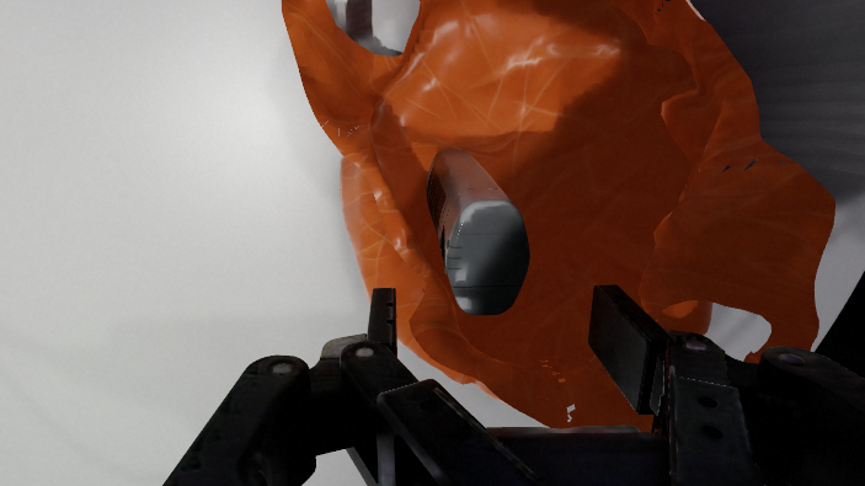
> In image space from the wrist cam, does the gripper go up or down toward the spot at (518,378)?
Down.
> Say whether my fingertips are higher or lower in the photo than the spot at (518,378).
Higher.
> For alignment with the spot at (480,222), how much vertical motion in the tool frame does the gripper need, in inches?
0.9 inches up.
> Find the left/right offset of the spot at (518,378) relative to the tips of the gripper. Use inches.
0.7 inches to the right.
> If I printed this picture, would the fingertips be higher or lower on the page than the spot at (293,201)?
Lower.
